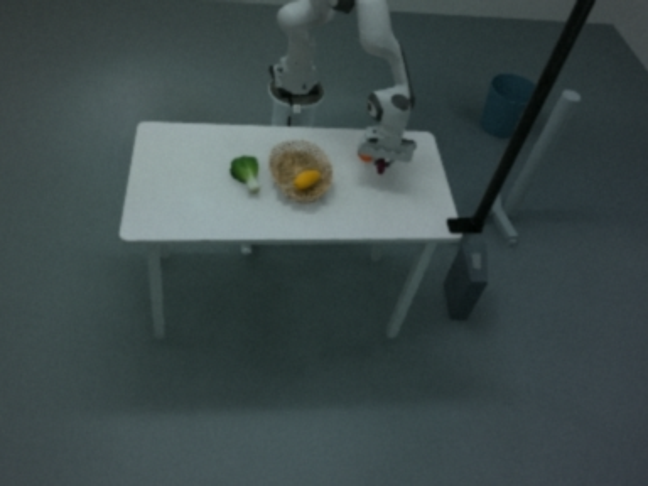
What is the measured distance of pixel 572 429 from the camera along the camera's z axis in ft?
8.949

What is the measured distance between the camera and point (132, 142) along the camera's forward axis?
3467 mm

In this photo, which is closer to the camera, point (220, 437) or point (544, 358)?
point (220, 437)

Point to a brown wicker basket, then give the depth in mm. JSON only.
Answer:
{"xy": [289, 161], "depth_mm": 2423}

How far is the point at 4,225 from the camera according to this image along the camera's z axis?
9.711 feet

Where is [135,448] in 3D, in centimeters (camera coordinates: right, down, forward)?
(-71.3, 77.7, 237.3)

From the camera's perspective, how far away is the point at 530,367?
2.900 m

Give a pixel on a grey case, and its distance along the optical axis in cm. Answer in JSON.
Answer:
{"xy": [464, 286], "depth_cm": 284.4}

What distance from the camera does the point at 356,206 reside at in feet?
7.636

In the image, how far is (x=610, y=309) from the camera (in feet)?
10.477

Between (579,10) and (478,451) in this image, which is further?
(478,451)

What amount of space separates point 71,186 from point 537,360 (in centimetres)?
240.3

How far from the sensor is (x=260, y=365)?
105.85 inches

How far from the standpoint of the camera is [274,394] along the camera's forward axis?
102.84 inches

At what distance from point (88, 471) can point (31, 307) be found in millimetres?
800

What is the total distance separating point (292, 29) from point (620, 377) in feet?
6.819

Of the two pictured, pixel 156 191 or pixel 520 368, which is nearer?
pixel 156 191

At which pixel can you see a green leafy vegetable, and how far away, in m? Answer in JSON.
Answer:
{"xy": [248, 166], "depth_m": 2.302}

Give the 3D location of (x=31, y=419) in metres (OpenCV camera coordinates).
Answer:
(-1.123, 0.677, 2.377)

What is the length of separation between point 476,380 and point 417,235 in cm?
88.1
